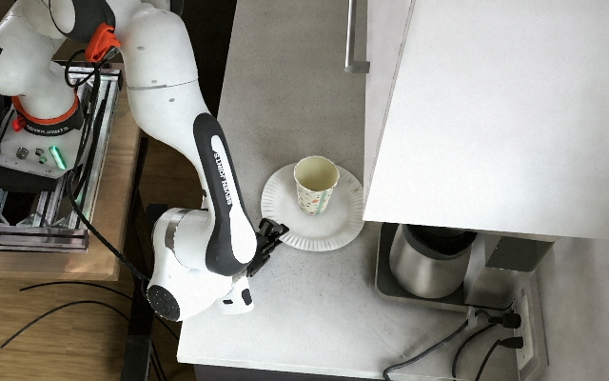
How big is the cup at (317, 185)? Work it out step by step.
Physical span ≈ 12.0 cm
Endpoints: (313, 156), (322, 211)
Span in pixels = √((322 − 313)² + (211 − 156)²) = 56 px
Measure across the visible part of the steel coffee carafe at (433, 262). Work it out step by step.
Physical span ≈ 14.7 cm
Endpoints: (389, 257), (467, 267)
Span in pixels = √((467 − 389)² + (267 − 257)²) = 79 px
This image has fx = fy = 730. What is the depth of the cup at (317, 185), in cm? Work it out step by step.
Distance = focal length × physical span / span in pixels = 730 × 12.0 / 56 = 156.4 cm
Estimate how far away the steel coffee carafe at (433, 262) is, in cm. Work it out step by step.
Distance = focal length × physical span / span in pixels = 730 × 14.7 / 79 = 135.8 cm
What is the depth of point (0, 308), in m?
2.323
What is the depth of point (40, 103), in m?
1.450
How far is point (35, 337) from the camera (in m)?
2.276
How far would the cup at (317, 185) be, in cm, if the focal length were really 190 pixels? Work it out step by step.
Distance = focal length × physical span / span in pixels = 190 × 12.0 / 56 = 40.7 cm
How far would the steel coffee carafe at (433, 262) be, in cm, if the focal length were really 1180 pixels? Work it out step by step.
Distance = focal length × physical span / span in pixels = 1180 × 14.7 / 79 = 219.6 cm
